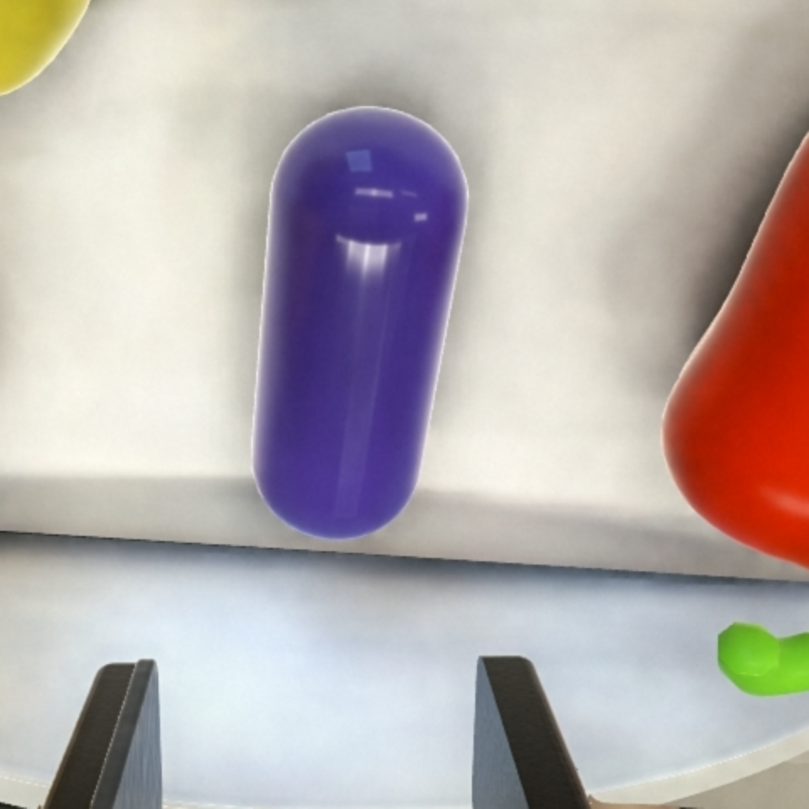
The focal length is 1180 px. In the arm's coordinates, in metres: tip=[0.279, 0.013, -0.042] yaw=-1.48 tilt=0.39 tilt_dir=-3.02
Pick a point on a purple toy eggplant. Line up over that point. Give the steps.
Purple toy eggplant: pixel (346, 169)
Going straight down, the gripper lands at: (315, 508)
Offset right in the picture ≈ 0.003 m
Offset up in the picture ≈ 0.053 m
Picture right, in the arm's axes = (cos(yaw), sin(yaw)) = (cos(-1.48), sin(-1.48)) = (0.091, -0.996)
Picture up, in the arm's axes = (-sin(yaw), cos(yaw)) = (0.996, 0.091)
Move = offset right * picture right + offset up * picture up = 0.003 * (0.091, -0.996) + 0.053 * (0.996, 0.091) = (0.053, 0.002) m
New position = tip + move = (0.279, 0.013) + (0.053, 0.002) = (0.332, 0.015) m
Length of the move = sqrt(0.053^2 + 0.002^2) = 0.053 m
Lined up before moving (within 0.02 m)? 0.053 >= 0.02, so no
